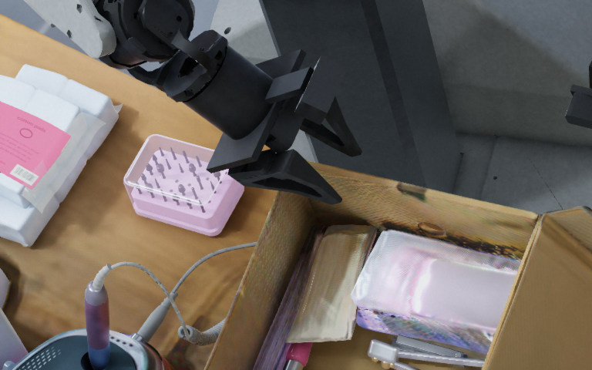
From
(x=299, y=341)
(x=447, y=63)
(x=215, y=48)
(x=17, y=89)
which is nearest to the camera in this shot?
(x=215, y=48)

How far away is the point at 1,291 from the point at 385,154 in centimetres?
56.9

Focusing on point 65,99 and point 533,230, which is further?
point 65,99

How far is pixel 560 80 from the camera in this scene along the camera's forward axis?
2500 mm

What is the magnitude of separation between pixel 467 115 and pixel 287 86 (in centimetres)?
88.1

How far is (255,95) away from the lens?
1.77 m

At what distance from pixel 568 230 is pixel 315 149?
2.211ft

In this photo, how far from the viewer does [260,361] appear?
6.184 feet

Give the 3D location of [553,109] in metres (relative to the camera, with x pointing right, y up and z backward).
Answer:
(0.284, 0.084, -2.539)

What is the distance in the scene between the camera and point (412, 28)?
2328 millimetres

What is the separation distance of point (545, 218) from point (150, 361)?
339mm

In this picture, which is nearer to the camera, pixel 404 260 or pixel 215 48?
pixel 215 48

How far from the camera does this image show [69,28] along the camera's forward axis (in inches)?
68.68

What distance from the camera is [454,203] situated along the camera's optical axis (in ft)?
5.98

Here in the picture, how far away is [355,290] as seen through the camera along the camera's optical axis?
6.165 ft

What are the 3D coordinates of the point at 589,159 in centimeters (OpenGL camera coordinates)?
(32.9, 2.9, -258.3)

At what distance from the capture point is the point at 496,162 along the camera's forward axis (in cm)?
260.3
